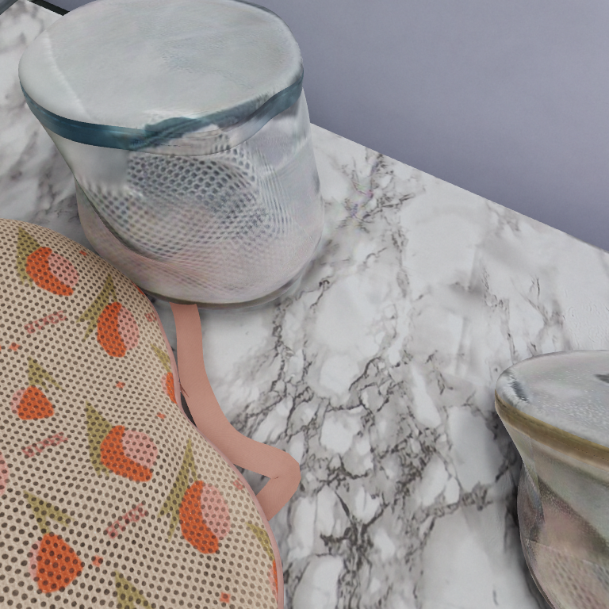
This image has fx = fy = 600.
I'd like to know the distance between the white round mesh laundry bag at [221, 166] and the spot at pixel [512, 488].
A. 28 centimetres
B. 44 centimetres
C. 18 centimetres
D. 11 centimetres
A
In this picture, how far from the camera is the white round mesh laundry bag at [221, 166]?
A. 29 centimetres
B. 14 centimetres
A
Judging from the image, how far is the spot at pixel [48, 359] from the spot at pixel [442, 5]?
A. 62 centimetres
B. 42 centimetres
B
